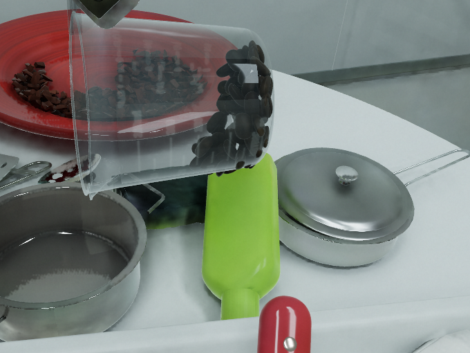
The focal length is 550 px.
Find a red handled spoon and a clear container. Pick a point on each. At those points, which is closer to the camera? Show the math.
Red handled spoon: at (276, 328), depth: about 17.6 cm
Clear container: at (209, 108), depth: about 22.3 cm
Compare the depths: 17.6 < 22.3
Closer: red handled spoon
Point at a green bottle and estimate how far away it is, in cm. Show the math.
Position in the image: (237, 238)
Edge pixels: (204, 228), (278, 225)
Span in pixels = sqrt((278 - 204)^2 + (228 - 225)^2) = 74 px
True span: about 4.3 cm
Distance from the camera = focal length * true span / span in pixels = 550 * 4.3 / 74 = 32.0 cm
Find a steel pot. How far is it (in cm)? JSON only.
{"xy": [77, 256], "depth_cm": 32.6}
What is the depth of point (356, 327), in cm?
27.0
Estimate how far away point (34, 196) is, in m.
0.317
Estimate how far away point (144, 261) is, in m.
0.331
